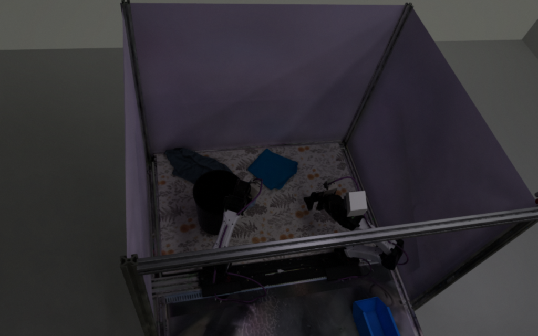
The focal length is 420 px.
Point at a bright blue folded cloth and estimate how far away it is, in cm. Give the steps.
Location: (276, 170)
Edges: (259, 154), (287, 179)
Span in the image = sqrt((287 - 259)^2 + (179 - 154)^2) = 38 px
Real span: about 22.4 cm
Distance from the camera = focal length * real span / span in the image = 420 * 22.4 / 38 = 247.6 cm
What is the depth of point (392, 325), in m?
1.87
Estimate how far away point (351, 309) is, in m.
2.01
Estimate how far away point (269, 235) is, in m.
2.18
